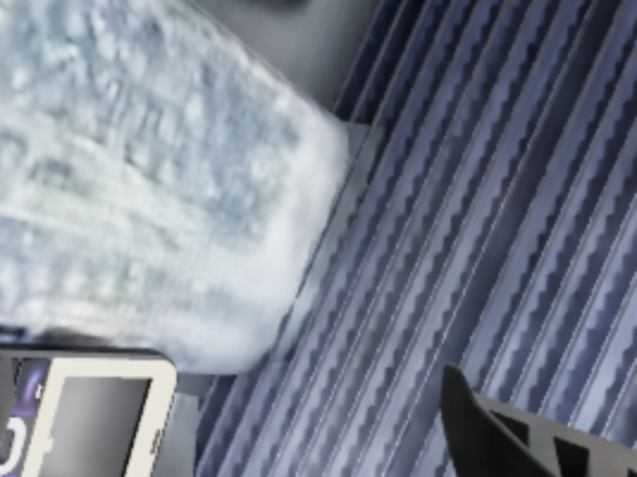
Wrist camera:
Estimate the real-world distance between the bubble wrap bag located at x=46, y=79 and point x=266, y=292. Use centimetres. 11.4
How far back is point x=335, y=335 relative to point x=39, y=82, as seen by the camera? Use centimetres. 8.9
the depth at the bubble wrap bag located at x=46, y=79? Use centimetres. 29.0
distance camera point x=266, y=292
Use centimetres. 37.7
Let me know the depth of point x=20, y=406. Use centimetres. 32.1
